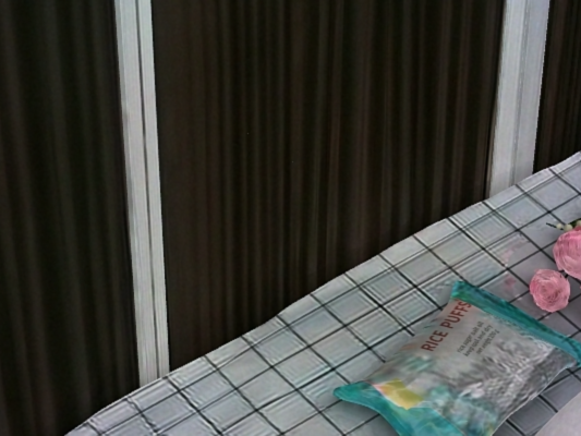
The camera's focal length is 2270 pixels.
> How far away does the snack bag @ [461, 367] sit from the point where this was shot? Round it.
Approximately 2.3 meters
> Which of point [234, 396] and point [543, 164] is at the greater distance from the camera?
Point [543, 164]
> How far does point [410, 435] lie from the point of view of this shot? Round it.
Approximately 2.2 meters
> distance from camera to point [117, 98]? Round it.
Approximately 2.1 meters
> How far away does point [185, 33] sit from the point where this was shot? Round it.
Approximately 2.2 meters
